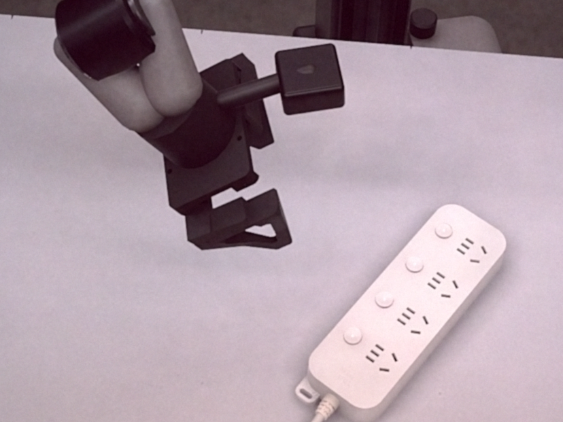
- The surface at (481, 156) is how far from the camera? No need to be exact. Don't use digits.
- One hundred nine centimetres
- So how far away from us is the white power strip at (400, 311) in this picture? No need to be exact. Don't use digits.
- Ninety-seven centimetres
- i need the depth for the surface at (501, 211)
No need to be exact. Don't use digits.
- One hundred six centimetres
